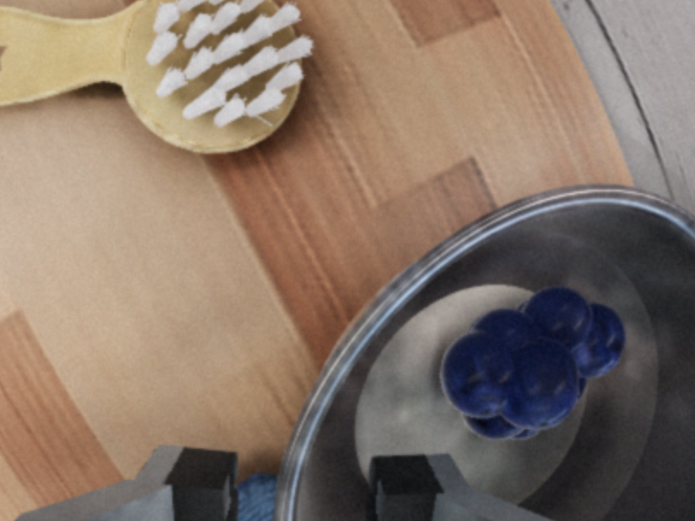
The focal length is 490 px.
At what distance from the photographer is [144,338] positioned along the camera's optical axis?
108 millimetres

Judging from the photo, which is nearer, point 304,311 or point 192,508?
point 192,508

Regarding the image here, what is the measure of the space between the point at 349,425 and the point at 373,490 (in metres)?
0.038

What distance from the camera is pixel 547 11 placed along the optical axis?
0.122m

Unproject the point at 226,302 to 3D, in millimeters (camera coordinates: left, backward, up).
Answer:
(28, -111, -10)

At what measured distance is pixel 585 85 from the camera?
126 mm

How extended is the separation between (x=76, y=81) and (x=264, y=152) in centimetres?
4.7

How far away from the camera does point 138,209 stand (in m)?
0.106

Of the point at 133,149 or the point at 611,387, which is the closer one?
the point at 133,149

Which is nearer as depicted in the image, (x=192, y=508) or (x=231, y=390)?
(x=192, y=508)

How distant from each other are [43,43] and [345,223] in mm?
89

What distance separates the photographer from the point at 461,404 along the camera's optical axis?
9.5cm

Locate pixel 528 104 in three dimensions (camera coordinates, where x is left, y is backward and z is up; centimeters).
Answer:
(-5.0, -12.2, 4.2)

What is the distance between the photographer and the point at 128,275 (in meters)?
0.106

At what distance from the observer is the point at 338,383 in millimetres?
70

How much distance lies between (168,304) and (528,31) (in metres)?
0.120

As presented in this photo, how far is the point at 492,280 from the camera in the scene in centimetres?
12.2
